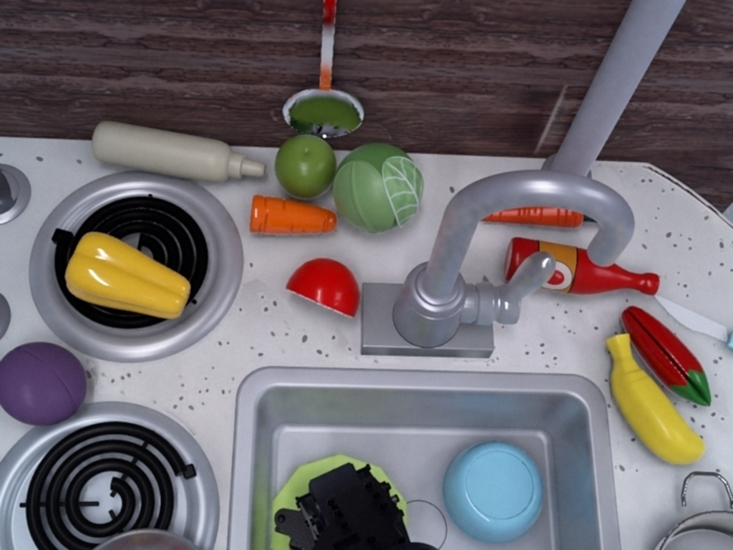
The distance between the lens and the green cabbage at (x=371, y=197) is 26.0 in.
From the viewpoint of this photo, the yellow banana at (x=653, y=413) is 25.2 in away.
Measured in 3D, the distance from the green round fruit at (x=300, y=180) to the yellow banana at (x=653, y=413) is 11.6 in.
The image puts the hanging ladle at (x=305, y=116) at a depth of 27.3 in.
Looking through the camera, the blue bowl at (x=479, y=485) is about 26.9 in away.
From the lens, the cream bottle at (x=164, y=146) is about 27.4 in away.
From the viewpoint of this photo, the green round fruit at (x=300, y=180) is 27.0 in away.
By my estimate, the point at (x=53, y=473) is 24.6 in from the camera.
